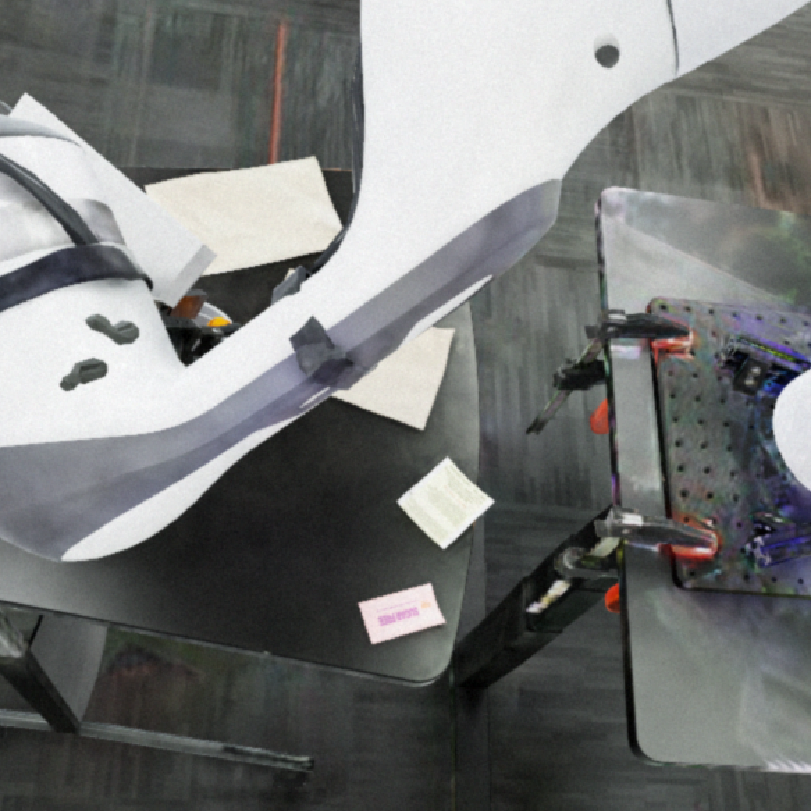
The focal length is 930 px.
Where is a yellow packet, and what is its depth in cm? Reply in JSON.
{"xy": [459, 502], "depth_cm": 78.4}
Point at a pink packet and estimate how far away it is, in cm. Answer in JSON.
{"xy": [399, 621], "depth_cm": 74.0}
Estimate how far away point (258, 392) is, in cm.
33.4
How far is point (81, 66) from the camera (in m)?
2.170
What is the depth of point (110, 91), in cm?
215.6
